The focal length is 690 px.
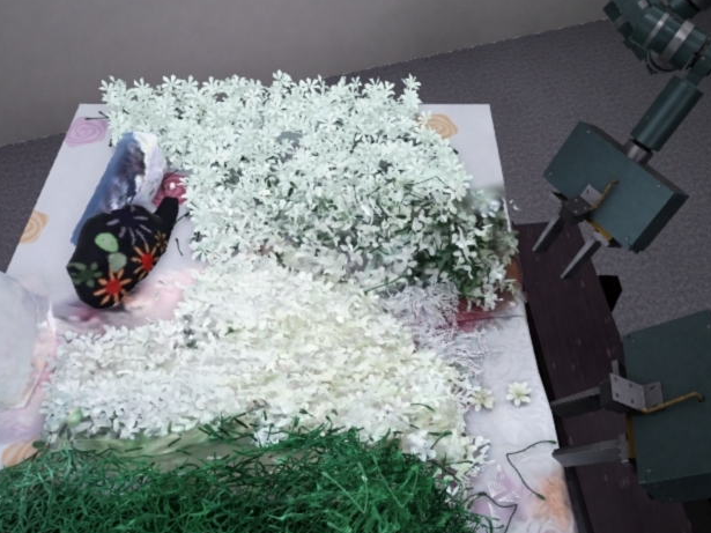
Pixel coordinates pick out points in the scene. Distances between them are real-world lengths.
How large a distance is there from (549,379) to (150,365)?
0.721m

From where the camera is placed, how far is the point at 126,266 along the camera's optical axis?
98.9 cm

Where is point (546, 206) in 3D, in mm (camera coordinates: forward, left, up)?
(2284, -636, 201)

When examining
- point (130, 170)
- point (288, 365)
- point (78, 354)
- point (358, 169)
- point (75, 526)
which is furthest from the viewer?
point (358, 169)

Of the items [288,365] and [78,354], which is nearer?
[288,365]

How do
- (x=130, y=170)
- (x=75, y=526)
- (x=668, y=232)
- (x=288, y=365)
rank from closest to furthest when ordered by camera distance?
(x=75, y=526) → (x=288, y=365) → (x=130, y=170) → (x=668, y=232)

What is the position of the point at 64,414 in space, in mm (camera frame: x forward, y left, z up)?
(853, 358, -182)

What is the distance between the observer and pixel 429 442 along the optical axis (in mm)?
804

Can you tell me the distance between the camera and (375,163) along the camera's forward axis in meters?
1.154

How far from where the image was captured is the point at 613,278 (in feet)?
4.727

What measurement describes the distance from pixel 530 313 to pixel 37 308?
2.867 ft

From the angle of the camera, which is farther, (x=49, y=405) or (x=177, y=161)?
(x=177, y=161)

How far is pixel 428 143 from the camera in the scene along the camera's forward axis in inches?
46.67

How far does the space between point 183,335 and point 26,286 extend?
1.000ft

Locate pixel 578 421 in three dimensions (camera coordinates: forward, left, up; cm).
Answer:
(118.9, -38.5, -26.7)

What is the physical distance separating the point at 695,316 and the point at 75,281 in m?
0.772

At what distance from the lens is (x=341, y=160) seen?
1156 millimetres

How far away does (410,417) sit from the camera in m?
0.821

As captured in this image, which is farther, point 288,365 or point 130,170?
point 130,170

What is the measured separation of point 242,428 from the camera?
79.6cm

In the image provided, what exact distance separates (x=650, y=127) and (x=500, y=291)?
325 millimetres

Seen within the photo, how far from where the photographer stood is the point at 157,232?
3.452 feet

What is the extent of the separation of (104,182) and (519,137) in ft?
5.947
